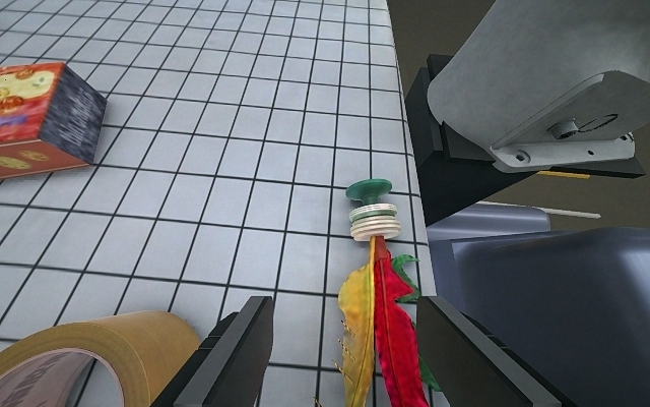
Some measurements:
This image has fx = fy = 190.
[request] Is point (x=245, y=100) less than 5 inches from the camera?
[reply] no
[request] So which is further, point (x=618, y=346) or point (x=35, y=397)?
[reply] point (x=618, y=346)
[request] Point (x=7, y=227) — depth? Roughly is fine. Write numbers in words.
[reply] six inches
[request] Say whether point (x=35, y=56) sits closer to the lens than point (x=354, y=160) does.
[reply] no
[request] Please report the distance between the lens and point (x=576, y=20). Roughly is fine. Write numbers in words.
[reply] five inches
